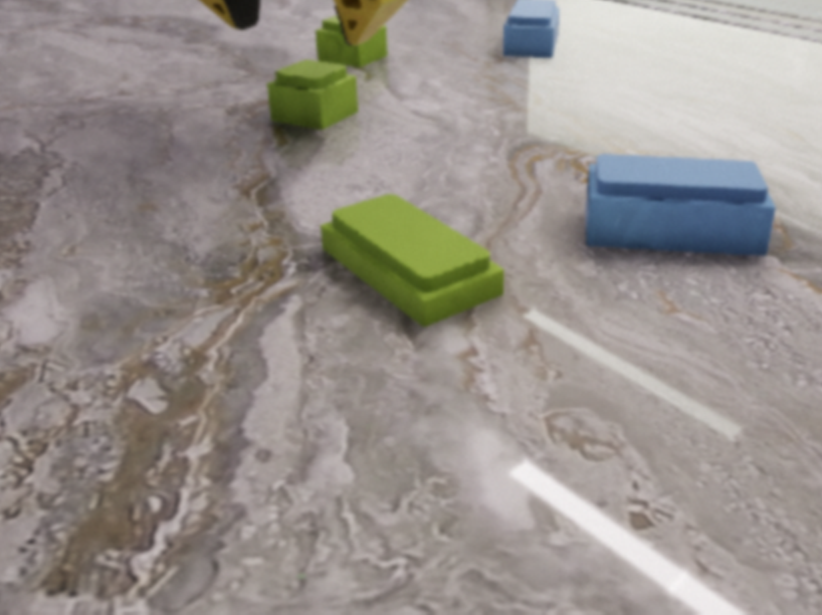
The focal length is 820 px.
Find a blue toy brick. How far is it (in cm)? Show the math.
Location: (520, 40)
Edge pixels: (504, 27), (559, 27)
Size in pixels = 559 - 504 = 55 px
Real size ≈ 3.5 cm
Distance = focal length × real size / size in pixels = 820 × 3.5 / 55 = 52.2 cm
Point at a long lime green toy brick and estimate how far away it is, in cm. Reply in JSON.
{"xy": [436, 257], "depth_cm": 25.6}
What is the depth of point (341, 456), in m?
0.199
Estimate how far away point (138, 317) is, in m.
0.252
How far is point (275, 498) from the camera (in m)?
0.187
